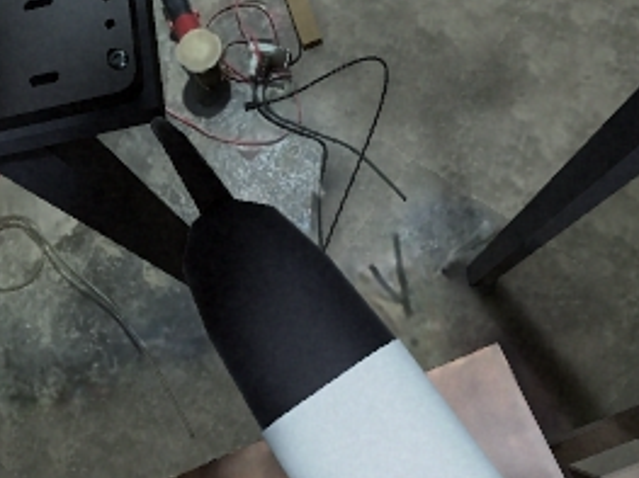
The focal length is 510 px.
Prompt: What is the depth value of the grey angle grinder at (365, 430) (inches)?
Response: Approximately 5.8 in.

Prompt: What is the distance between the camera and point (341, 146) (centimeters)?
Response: 118.7 cm or so.

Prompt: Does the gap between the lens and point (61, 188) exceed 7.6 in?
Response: Yes

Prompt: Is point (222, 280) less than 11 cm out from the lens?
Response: No

